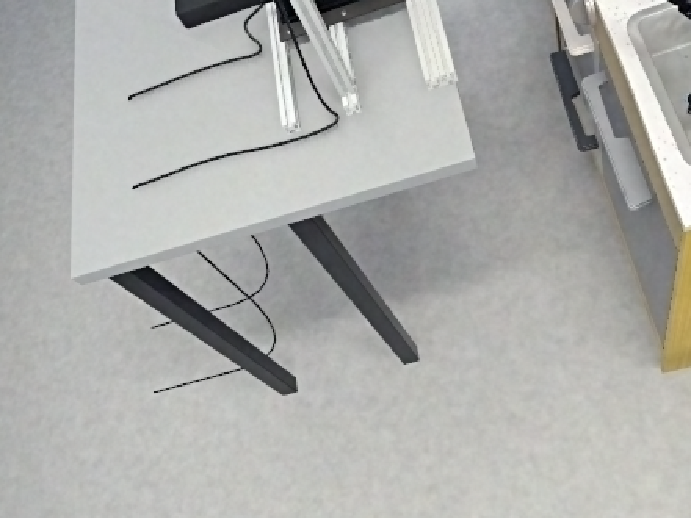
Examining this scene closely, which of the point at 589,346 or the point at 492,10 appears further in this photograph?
the point at 492,10

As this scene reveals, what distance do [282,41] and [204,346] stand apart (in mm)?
865

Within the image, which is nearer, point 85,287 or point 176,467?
point 176,467

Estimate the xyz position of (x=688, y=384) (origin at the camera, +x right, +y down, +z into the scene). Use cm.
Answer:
(63.7, 23.2, 137.3)

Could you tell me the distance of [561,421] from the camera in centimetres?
141.9

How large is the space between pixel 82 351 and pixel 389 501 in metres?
0.84

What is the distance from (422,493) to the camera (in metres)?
1.45

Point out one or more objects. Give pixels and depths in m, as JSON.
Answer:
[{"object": "cabinet door", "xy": [616, 130], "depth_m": 1.194}]

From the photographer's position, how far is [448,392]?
1.52 m

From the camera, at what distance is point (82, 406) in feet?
5.85

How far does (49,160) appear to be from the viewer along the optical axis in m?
2.16

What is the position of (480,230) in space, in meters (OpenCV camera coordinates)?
(0.293, -0.061, 1.647)

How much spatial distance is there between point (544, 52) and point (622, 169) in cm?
79.5

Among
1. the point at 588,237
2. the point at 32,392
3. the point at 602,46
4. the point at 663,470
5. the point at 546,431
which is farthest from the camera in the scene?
the point at 32,392

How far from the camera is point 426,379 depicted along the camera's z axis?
1542 mm

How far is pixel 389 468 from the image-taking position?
148.9 centimetres

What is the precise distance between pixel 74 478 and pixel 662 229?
4.385 ft

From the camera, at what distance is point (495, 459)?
1.43 meters
